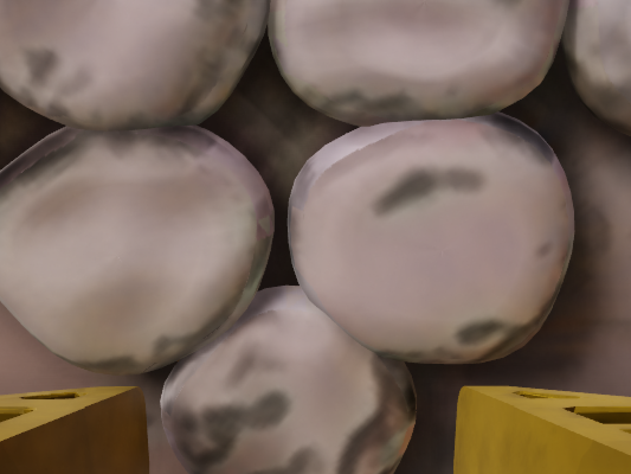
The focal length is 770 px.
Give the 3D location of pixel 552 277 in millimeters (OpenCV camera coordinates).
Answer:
(27, 5, 89)

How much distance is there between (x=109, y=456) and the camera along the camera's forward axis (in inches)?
3.08

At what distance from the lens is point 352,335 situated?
91 millimetres

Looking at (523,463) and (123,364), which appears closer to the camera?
(523,463)

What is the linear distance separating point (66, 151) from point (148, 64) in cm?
1.4

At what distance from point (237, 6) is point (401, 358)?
0.04 meters

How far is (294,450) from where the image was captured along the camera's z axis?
0.10 m

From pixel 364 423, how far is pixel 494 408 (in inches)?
0.85

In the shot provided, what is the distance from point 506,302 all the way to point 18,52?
0.199 ft

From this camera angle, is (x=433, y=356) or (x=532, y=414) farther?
(x=433, y=356)

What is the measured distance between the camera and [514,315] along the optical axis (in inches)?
3.49

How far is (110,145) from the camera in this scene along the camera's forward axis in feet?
0.28

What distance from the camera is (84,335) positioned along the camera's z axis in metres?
0.09

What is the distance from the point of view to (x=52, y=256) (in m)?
0.09

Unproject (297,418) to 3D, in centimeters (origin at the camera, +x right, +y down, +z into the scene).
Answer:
(-0.2, 2.2, 9.4)

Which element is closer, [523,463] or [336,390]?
[523,463]

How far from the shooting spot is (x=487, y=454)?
3.16 inches
